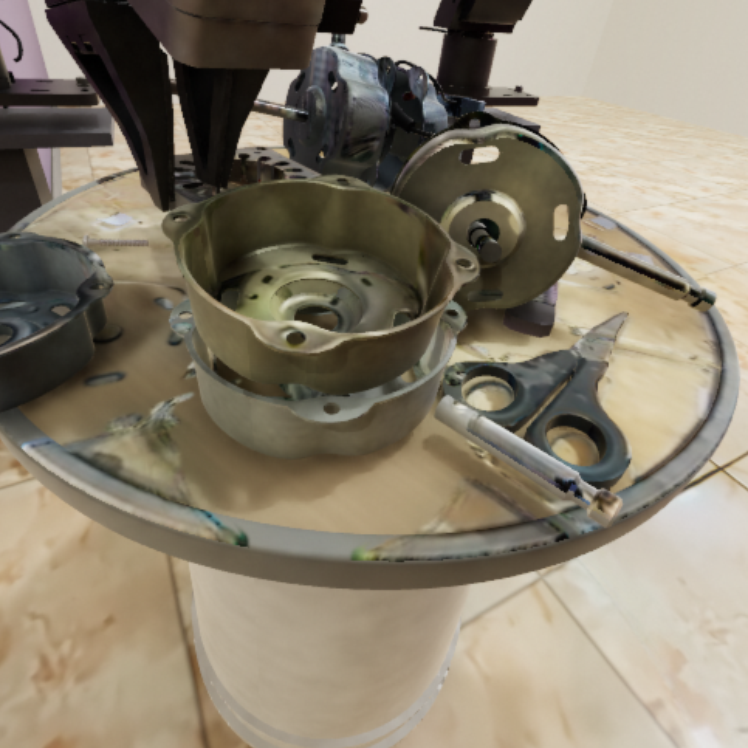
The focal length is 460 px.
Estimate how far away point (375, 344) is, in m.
0.124
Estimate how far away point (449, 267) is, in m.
0.146
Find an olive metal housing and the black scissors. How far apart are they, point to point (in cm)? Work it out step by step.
Olive metal housing: pixel (250, 228), depth ≈ 18.0 cm
Black scissors: pixel (578, 411), depth ≈ 16.5 cm
Offset across the image ≈ 13.8 cm
Depth offset = 18.0 - 16.5 = 1.5 cm
Total distance = √(offset across the image² + depth offset²) = √(13.8² + 1.5²) = 13.9 cm
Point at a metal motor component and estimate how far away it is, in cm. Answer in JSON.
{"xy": [514, 178], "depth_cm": 17.9}
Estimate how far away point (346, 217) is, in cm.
18.6
